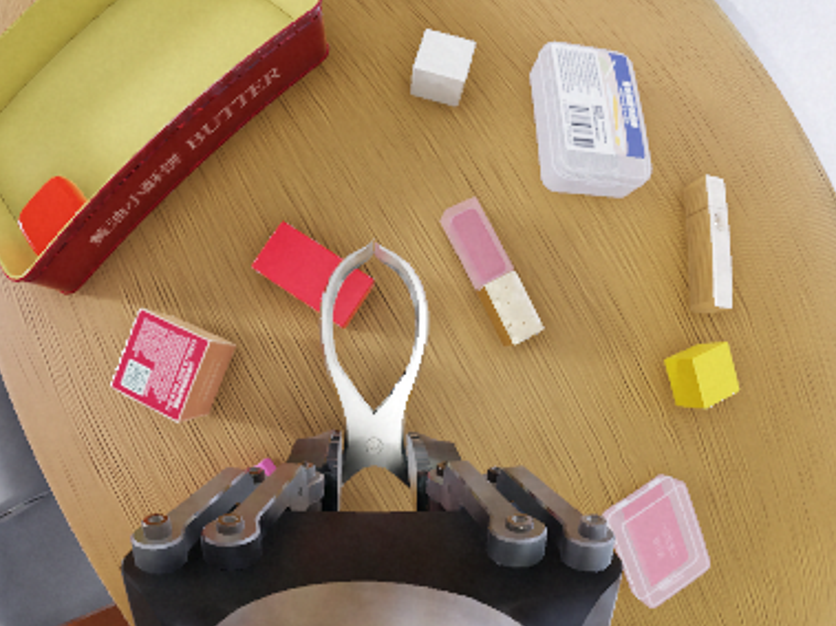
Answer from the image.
<question>What left-right shift would put the TCP in line with the carton box seen at <181, 391>?</question>
<answer>From here, 9.3 cm to the left.</answer>
<question>From the jaws, how far left or right is the yellow cube seen at <700, 369>?</question>
<answer>Looks like 18.4 cm to the right.</answer>
<question>how far in front of the tool tip is the carton box seen at <181, 391>, along the approach</question>
<answer>Something like 3.6 cm.</answer>
<question>What is the lateral distance, with direction, from the gripper tips to the pink lip gloss seen at <501, 307>?</question>
<answer>6.6 cm to the right to line up with the pink lip gloss seen at <501, 307>.</answer>
<question>Horizontal and vertical move so the jaws point at the small translucent case seen at <662, 505>?</question>
<answer>You'd go 16.5 cm to the right and 6.3 cm down.</answer>
<question>After a 15 cm push forward along its pointing axis, is the end effector still shy of the white cube seen at <437, 51>?</question>
<answer>no</answer>
